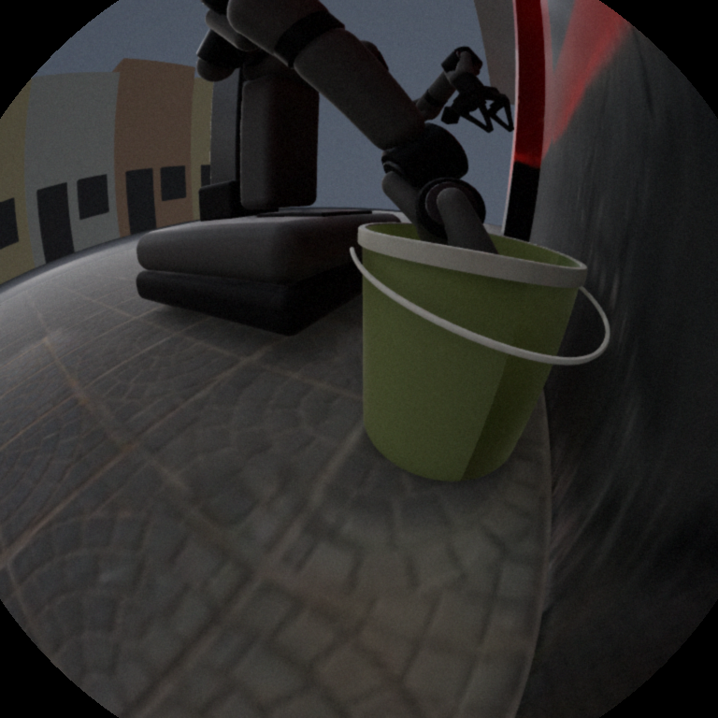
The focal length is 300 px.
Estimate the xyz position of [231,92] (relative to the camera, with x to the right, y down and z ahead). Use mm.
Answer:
(-278, -581, 419)

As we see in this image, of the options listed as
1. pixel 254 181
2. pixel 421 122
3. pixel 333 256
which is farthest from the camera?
pixel 254 181

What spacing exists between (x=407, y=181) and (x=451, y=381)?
0.559ft

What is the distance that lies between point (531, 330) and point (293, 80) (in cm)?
62.2

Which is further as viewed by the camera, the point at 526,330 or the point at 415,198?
the point at 415,198

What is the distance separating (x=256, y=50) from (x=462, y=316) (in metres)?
0.589

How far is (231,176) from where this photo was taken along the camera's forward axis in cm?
52.2

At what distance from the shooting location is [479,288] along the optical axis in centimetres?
15.7

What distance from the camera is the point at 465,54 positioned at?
0.358m

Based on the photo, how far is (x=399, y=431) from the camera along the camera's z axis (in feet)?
0.779

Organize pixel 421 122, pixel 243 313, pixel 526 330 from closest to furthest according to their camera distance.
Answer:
pixel 526 330 < pixel 421 122 < pixel 243 313

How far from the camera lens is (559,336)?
182mm

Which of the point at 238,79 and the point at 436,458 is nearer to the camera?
the point at 436,458

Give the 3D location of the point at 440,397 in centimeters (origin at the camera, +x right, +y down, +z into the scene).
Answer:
(5.7, 2.7, 20.1)

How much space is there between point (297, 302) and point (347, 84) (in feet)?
0.854

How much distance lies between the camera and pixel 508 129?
44.7cm

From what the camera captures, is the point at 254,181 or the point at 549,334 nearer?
the point at 549,334

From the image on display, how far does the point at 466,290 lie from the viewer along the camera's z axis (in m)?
0.160

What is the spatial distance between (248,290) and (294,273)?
7.5cm

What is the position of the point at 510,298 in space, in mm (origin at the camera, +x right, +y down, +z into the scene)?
(88, -35, 155)

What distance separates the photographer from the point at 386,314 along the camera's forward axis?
0.205 meters

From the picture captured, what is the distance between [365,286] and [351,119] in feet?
0.496

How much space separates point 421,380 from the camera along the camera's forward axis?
20.3 centimetres
